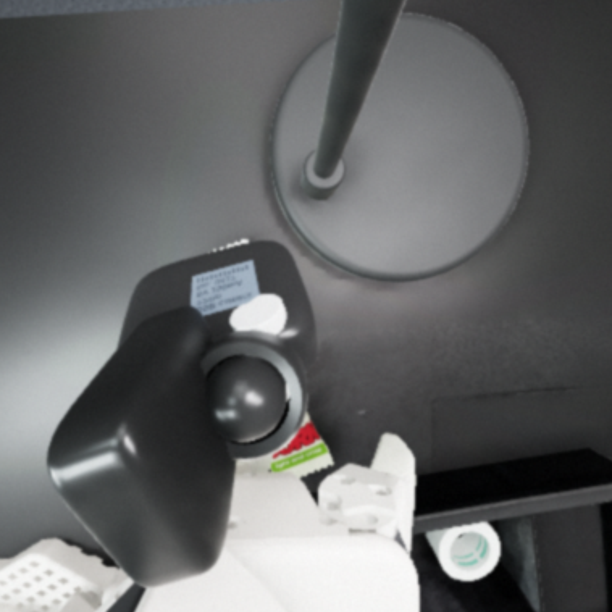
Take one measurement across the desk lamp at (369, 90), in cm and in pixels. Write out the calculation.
True size ≈ 14.0 cm
Opposite edges: (282, 90), (516, 90)
Size in pixels = 516 - 282 = 234 px
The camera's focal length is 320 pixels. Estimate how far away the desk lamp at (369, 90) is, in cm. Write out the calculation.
Depth = focal length * true size / size in pixels = 320 * 14.0 / 234 = 19.1 cm
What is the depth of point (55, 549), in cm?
21.7
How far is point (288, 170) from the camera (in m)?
0.192
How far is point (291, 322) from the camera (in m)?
0.064
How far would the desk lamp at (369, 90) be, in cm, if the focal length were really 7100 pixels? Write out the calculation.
Depth = focal length * true size / size in pixels = 7100 * 14.0 / 234 = 424.8 cm
